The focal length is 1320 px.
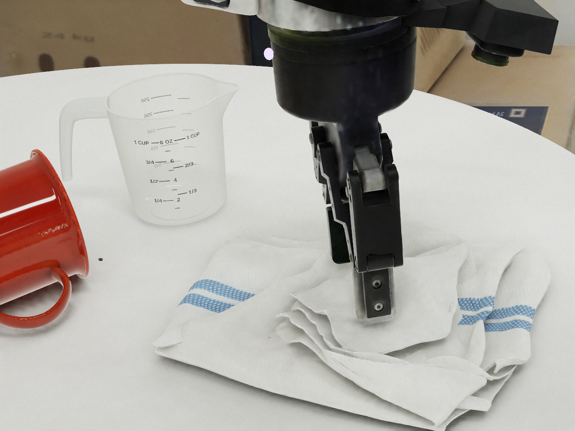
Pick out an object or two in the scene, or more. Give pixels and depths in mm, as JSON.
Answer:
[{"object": "clear plastic measuring jug", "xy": [186, 150], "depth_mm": 891}, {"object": "red mug", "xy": [29, 187], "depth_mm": 819}, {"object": "white tea towel", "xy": [282, 322], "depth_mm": 771}]

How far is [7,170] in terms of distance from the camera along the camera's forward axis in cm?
83.5

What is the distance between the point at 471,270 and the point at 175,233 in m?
0.220

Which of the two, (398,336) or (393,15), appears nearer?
(393,15)

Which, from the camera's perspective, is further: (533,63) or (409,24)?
(533,63)

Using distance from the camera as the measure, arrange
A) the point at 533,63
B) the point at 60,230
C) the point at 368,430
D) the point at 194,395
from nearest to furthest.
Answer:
the point at 368,430, the point at 194,395, the point at 60,230, the point at 533,63

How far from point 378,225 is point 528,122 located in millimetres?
842

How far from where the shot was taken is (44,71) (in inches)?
65.56

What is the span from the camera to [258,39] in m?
1.528

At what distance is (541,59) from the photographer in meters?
1.646

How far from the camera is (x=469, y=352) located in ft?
2.399

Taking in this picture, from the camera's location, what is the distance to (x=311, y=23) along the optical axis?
65.5cm

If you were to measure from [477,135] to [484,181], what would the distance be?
78 mm

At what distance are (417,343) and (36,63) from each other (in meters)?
1.045

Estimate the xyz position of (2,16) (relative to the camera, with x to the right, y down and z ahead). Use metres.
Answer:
(-0.355, -0.248, 1.648)

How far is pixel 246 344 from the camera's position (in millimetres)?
750

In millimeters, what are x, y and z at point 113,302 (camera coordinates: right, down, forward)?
(-111, 55, 841)

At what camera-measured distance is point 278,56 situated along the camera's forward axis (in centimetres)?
68.9
